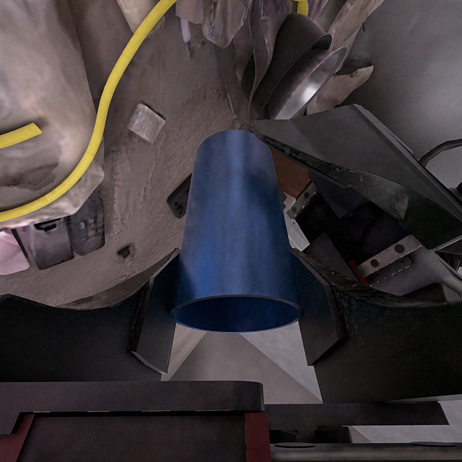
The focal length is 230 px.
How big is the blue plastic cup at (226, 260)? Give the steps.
Actual span: about 13.2 cm
Endpoints: (202, 142), (241, 332)
Apparent span = sqrt((241 - 202)^2 + (332 - 142)^2) = 194 px
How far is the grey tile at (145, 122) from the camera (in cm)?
26.4
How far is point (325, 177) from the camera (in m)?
0.134
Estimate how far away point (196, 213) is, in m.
0.131
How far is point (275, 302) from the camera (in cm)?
14.5
